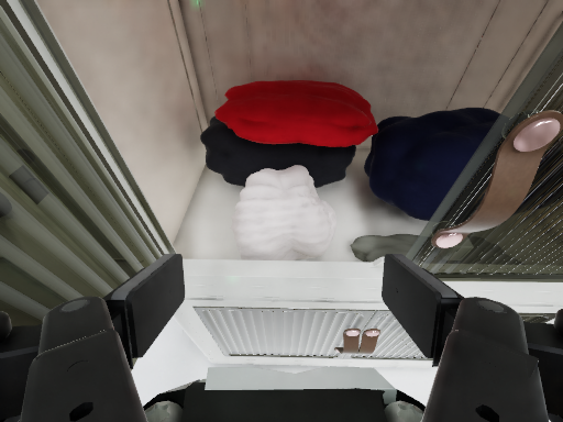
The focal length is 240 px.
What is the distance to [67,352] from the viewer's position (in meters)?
0.039

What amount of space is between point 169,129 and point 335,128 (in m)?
0.183

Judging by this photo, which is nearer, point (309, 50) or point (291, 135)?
point (291, 135)

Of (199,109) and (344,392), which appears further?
(199,109)

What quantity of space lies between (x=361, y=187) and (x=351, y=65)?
0.169m

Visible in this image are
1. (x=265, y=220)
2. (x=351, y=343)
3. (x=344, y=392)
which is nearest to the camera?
(x=344, y=392)

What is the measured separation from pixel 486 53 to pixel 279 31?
275mm

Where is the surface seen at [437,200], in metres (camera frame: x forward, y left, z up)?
(0.258, -0.167, 0.011)

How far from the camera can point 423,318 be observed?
0.075 m

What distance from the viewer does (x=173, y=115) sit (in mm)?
279

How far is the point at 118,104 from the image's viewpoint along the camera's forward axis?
187mm

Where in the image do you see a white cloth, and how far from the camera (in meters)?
[262, 217], 0.212 meters

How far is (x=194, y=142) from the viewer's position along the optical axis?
0.343 m

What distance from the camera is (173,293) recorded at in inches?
3.74

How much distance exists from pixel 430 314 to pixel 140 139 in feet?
0.799

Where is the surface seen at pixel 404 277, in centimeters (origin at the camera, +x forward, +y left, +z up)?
(8.7, -4.4, -2.4)

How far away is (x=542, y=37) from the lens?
0.306m

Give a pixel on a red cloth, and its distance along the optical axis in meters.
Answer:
(320, 124), 0.246 meters

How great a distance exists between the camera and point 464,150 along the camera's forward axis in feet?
0.757
